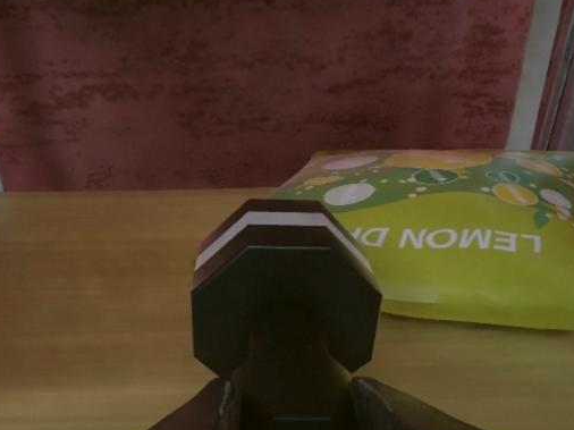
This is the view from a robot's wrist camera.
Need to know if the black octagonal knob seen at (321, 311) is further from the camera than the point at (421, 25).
No.
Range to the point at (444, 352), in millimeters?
159 mm from the camera.
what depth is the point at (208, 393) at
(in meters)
The depth is 0.076 m.
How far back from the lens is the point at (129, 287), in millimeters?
189 mm from the camera.
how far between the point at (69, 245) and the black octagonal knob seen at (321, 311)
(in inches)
It's about 6.0 in.
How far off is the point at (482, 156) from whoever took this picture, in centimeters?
Roughly 23.2 cm.
